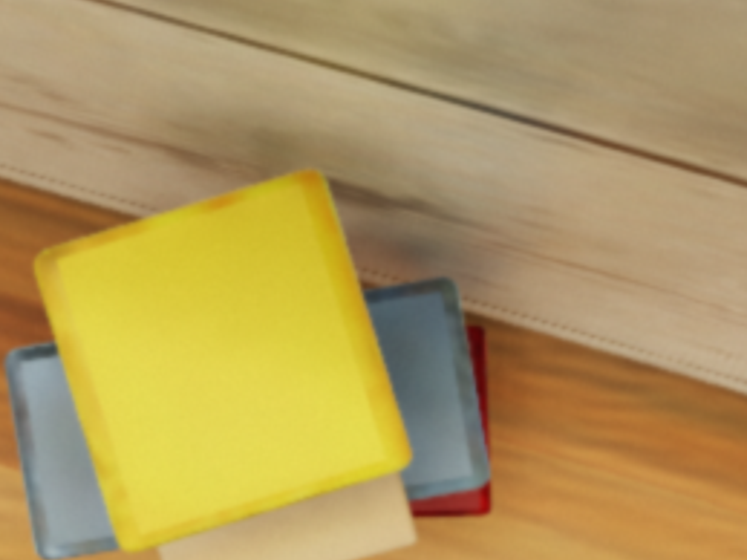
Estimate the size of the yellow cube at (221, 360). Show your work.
Physical size ≈ 2.9 cm
Endpoints: (175, 211), (268, 510)
Size in the image = √((268 − 175)² + (510 − 211)²) = 313 px
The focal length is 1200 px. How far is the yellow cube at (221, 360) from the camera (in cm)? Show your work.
Distance from the camera = focal length × physical size ÷ size in the image = 1200 × 2.9 ÷ 313 = 11.1 cm
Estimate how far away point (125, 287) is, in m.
0.111
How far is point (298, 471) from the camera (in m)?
0.110
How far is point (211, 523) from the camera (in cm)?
11.0
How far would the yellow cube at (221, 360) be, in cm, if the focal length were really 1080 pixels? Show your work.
Distance from the camera = focal length × physical size ÷ size in the image = 1080 × 2.9 ÷ 313 = 10.0 cm
